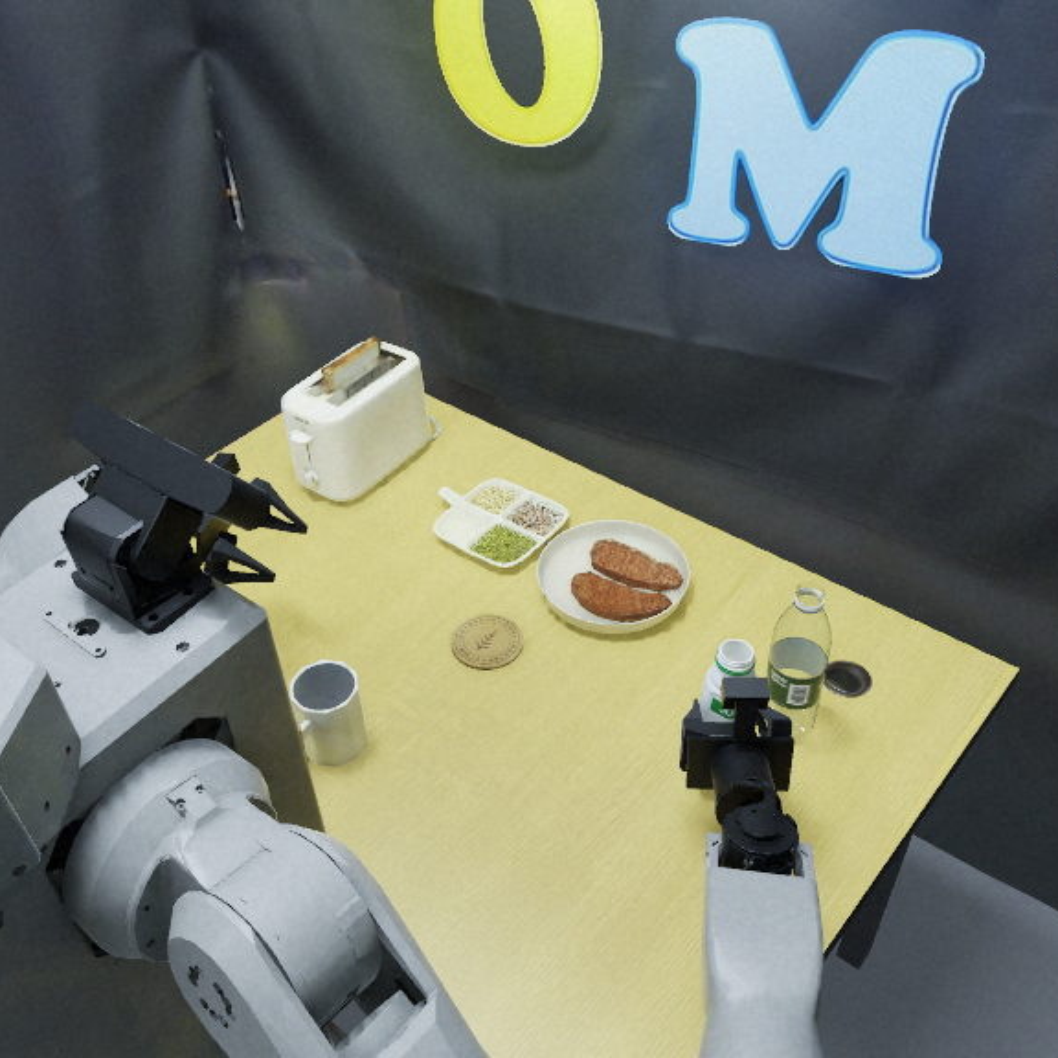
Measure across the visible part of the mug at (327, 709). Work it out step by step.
Actual size: about 13.1 cm
Opposite edges: (318, 661), (339, 767)
Size in pixels = sqrt((339 - 318)^2 + (767 - 661)^2) = 108 px
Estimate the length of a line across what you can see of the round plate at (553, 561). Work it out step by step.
Actual size: about 20.8 cm
Opposite edges: (536, 576), (688, 576)
Size in pixels = 688 - 536 = 152 px
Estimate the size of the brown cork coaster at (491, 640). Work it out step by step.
Actual size: about 9.5 cm
Opposite edges: (452, 641), (523, 641)
Size in pixels = 523 - 452 = 71 px
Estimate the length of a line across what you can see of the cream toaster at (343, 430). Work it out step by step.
Actual size: about 23.5 cm
Opposite edges: (290, 452), (425, 397)
Size in pixels = sqrt((425 - 290)^2 + (452 - 397)^2) = 146 px
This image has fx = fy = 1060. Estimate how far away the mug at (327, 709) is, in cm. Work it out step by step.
Depth = focal length * actual size / size in pixels = 1060 * 13.1 / 108 = 128.6 cm
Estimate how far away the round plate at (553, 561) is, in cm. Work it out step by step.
Depth = focal length * actual size / size in pixels = 1060 * 20.8 / 152 = 145.1 cm
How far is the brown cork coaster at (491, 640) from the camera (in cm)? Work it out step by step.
Depth = focal length * actual size / size in pixels = 1060 * 9.5 / 71 = 141.8 cm
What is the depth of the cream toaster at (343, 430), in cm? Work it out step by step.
Depth = focal length * actual size / size in pixels = 1060 * 23.5 / 146 = 170.6 cm
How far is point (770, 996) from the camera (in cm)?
81.1
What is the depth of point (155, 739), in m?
0.711
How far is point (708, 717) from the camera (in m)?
1.127
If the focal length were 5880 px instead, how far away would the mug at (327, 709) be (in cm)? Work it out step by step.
Depth = focal length * actual size / size in pixels = 5880 * 13.1 / 108 = 713.2 cm
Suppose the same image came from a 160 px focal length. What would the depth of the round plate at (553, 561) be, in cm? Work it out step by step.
Depth = focal length * actual size / size in pixels = 160 * 20.8 / 152 = 21.9 cm
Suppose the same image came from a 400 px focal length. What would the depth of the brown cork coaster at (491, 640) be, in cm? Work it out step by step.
Depth = focal length * actual size / size in pixels = 400 * 9.5 / 71 = 53.5 cm
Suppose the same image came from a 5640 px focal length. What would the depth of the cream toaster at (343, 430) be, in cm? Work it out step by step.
Depth = focal length * actual size / size in pixels = 5640 * 23.5 / 146 = 907.8 cm
